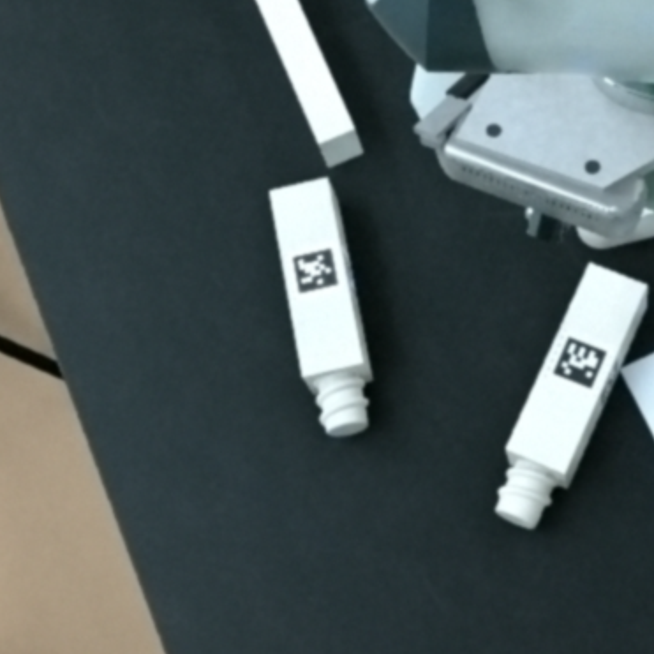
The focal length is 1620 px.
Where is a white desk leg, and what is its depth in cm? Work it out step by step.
Location: (524, 496)
Edge pixels: (513, 523), (620, 275)
Span in the image = sqrt((620 - 513)^2 + (523 - 275)^2) = 270 px
Physical span: about 12.8 cm
Depth = focal length * physical span / span in the image = 1620 * 12.8 / 270 = 76.8 cm
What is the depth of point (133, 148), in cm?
86.1
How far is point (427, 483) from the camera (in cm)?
77.6
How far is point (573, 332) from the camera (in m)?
0.766
